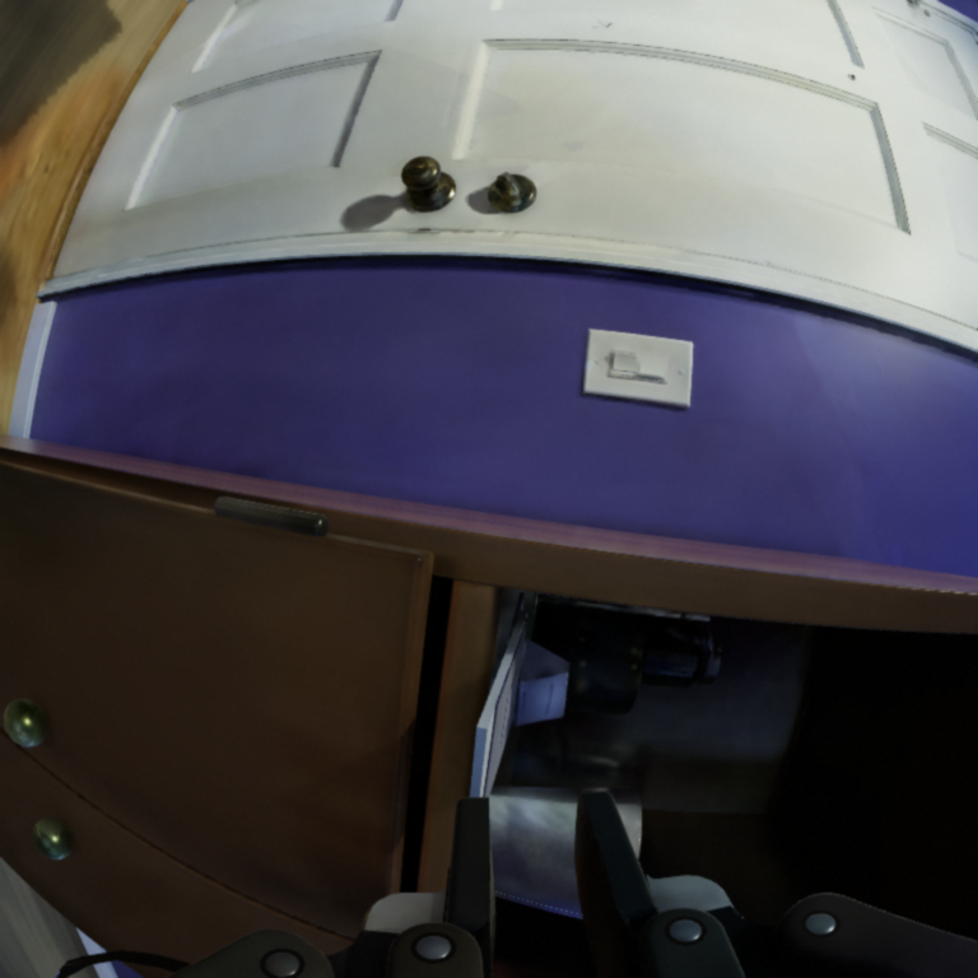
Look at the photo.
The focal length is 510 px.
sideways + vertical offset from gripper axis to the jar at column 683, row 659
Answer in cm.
16.5 cm right, 7.7 cm down

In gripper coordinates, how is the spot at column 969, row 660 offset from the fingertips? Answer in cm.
35.6 cm right, 5.6 cm down, 15.8 cm forward

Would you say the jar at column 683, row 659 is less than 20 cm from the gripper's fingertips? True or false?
False

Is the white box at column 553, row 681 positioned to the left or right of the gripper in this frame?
Right

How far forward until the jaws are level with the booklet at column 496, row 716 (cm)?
4.1 cm

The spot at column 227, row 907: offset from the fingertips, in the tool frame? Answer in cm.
13.0 cm left, 12.0 cm down, 6.8 cm forward

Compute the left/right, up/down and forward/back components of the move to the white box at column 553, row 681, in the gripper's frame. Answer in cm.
3.6 cm right, 6.2 cm down, 25.5 cm forward

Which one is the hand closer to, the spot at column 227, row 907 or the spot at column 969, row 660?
The spot at column 227, row 907

